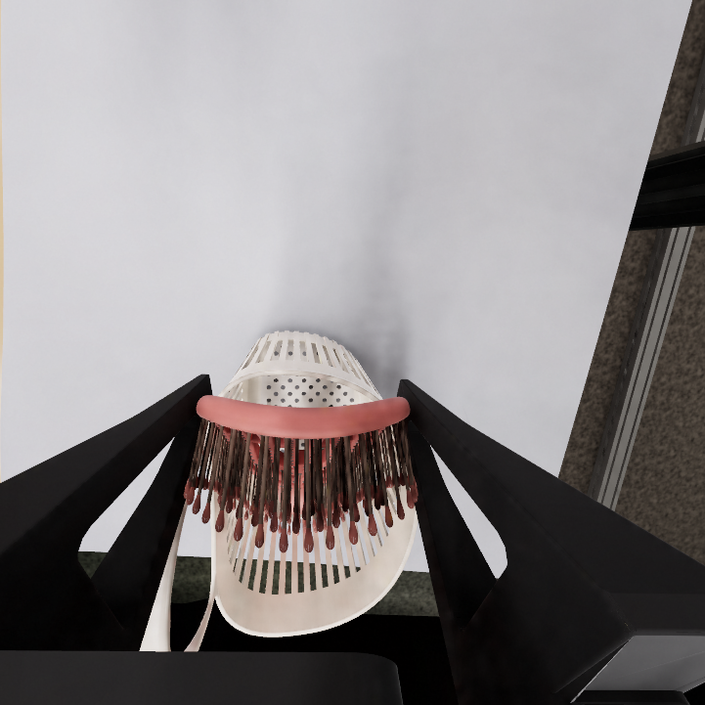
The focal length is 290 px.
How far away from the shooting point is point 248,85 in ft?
0.552

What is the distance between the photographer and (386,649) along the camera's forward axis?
120.3 cm

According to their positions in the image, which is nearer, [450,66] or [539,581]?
[539,581]

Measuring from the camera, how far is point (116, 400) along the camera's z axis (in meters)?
0.233

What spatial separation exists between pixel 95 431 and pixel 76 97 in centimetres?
26.3

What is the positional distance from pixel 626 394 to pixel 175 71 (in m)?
1.487

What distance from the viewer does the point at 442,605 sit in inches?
3.77

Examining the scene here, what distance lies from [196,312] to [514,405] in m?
0.296

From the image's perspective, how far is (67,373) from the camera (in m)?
0.217

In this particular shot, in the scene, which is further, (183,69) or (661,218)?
(661,218)

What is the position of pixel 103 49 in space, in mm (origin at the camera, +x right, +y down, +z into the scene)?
(-179, -216, 141)

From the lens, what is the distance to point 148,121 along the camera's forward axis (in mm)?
163

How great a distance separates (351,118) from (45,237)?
0.252 metres

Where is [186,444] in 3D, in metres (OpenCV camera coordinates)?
(-0.057, 0.026, 0.096)

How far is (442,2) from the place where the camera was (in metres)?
0.175

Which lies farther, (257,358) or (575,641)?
(257,358)

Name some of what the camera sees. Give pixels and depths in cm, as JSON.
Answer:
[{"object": "pink hairbrush", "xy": [338, 458], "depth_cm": 12.5}]

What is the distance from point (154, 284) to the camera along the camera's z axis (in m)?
0.205
